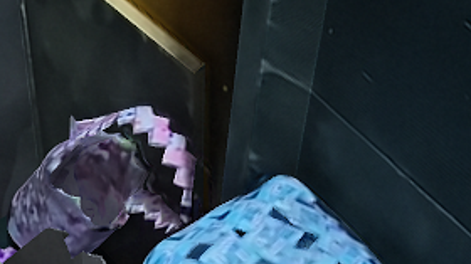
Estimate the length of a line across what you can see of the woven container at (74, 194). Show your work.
True span ≈ 9.9 cm
Opposite edges: (90, 119), (108, 236)
Span in pixels = √((108 − 90)² + (236 − 119)²) = 118 px
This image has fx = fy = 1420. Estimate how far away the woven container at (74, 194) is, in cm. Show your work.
Distance from the camera = focal length × true span ÷ span in pixels = 1420 × 9.9 ÷ 118 = 119.1 cm
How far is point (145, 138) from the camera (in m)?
1.134
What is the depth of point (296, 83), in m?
0.916
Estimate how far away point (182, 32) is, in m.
1.042
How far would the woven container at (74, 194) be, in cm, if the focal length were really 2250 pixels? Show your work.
Distance from the camera = focal length × true span ÷ span in pixels = 2250 × 9.9 ÷ 118 = 188.8 cm
